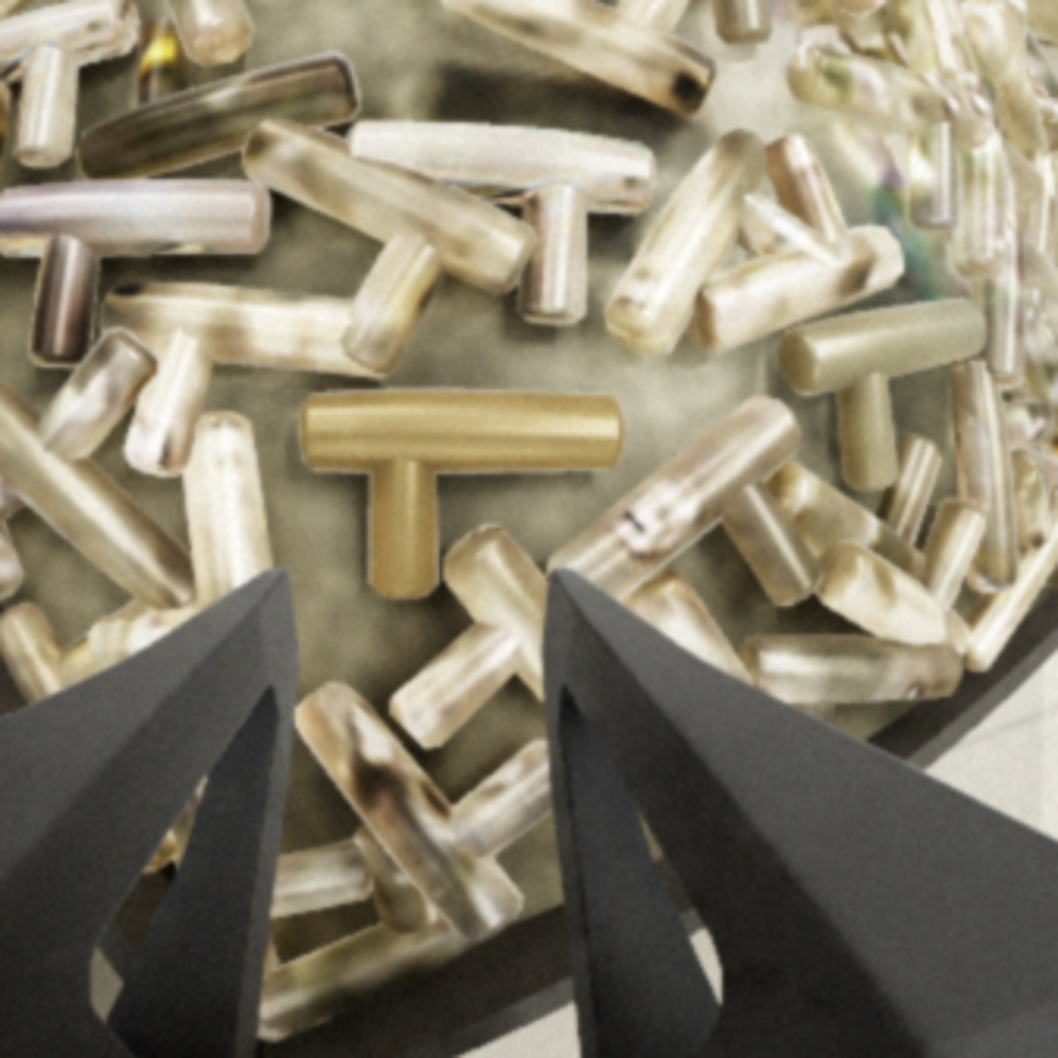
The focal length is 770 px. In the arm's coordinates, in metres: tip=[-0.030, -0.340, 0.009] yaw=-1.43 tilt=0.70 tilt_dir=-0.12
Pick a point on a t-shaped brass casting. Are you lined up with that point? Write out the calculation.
T-shaped brass casting: at (550, 434)
Going straight down, the gripper lands at: (384, 613)
Gap right in the picture: about 0.022 m
Gap up in the picture: about 0.025 m
Picture right, in the arm's axes = (cos(yaw), sin(yaw)) = (cos(-1.43), sin(-1.43)) = (0.140, -0.990)
Picture up, in the arm's axes = (-sin(yaw), cos(yaw)) = (0.990, 0.140)
Move = gap right * picture right + gap up * picture up = 0.022 * (0.140, -0.990) + 0.025 * (0.990, 0.140) = (0.028, -0.018) m
Goal = tip + move = (-0.030, -0.340) + (0.028, -0.018) = (-0.002, -0.358) m
Distance to move = sqrt(0.028^2 + (-0.018)^2) = 0.033 m
Lined up (within 0.02 m)? 0.033 >= 0.02, so no
